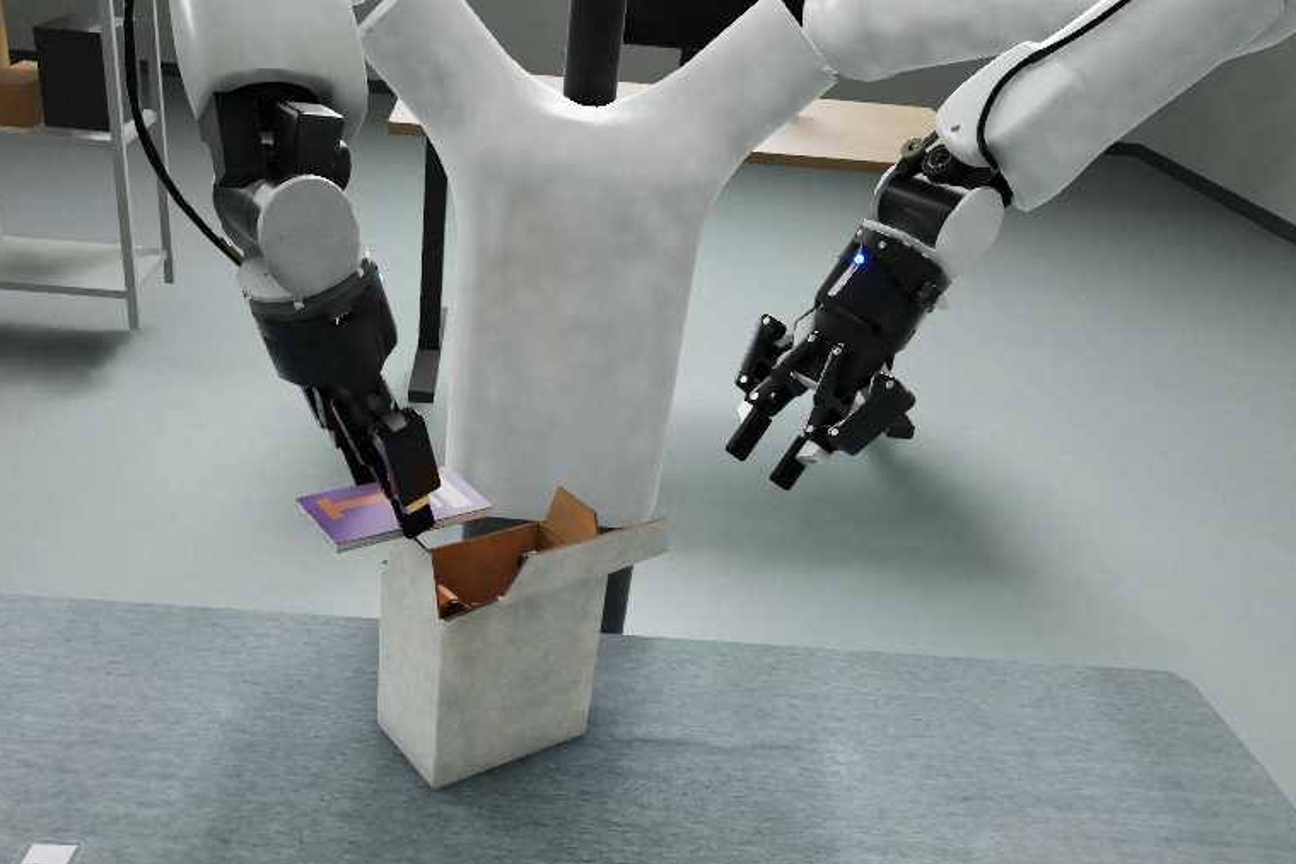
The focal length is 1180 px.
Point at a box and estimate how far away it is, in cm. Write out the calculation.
Pixel: (470, 711)
Opposite edges: (493, 532), (560, 742)
Size in the image = √((560 − 493)² + (742 − 532)²) = 220 px
Actual size ≈ 16.7 cm
Distance = focal length × actual size / size in the image = 1180 × 16.7 / 220 = 89.6 cm
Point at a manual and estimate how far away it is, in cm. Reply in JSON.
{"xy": [344, 523], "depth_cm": 74.0}
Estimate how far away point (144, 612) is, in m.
1.00
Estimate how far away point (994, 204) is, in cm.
80.0
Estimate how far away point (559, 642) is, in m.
0.84
